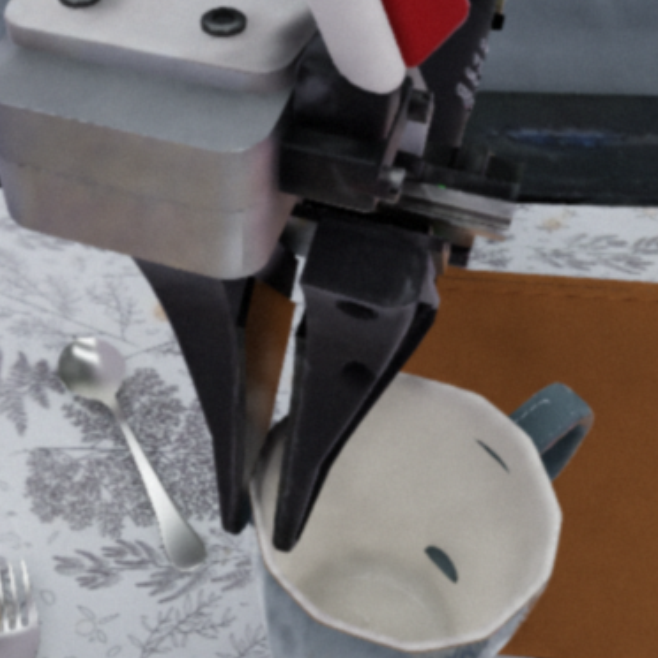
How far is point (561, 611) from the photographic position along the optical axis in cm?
43.4

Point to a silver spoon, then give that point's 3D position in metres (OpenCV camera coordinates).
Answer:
(89, 375), at (-0.127, 0.025, 0.531)

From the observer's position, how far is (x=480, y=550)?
325 mm

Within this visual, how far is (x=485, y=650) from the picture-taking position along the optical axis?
0.259 metres

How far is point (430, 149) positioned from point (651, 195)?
1.623 feet

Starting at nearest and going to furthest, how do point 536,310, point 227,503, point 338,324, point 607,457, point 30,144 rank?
point 30,144 → point 338,324 → point 227,503 → point 607,457 → point 536,310

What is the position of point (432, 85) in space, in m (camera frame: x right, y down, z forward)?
(0.022, -0.051, 0.216)

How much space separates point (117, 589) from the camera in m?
0.441

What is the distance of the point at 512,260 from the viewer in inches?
23.86

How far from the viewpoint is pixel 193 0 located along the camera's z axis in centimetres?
14.1

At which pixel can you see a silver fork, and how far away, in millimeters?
(9, 657), 413 millimeters

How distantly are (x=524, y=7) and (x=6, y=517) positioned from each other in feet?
1.961

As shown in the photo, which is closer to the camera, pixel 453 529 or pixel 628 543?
pixel 453 529

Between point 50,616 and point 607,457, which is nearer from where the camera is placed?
point 50,616

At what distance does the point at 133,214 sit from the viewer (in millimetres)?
139

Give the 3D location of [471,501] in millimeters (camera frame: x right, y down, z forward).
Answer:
(45, 54, 320)

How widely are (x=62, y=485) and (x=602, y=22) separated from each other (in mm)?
580

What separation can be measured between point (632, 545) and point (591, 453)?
5.3cm

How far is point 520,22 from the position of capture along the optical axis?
2.702 ft
